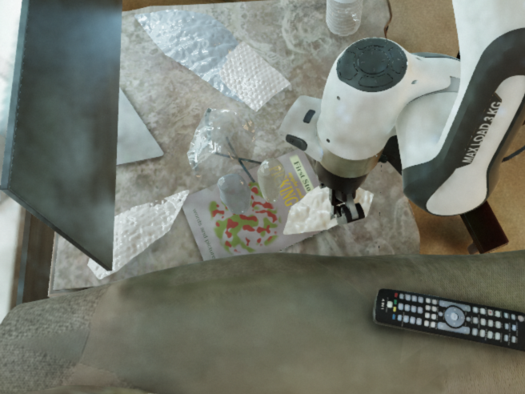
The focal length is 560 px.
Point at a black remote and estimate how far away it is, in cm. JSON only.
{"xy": [470, 327], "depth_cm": 70.9}
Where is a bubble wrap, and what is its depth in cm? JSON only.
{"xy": [140, 221], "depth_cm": 93.4}
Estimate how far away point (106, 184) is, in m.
0.81
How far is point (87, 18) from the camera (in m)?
0.76
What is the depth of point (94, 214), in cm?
73.5
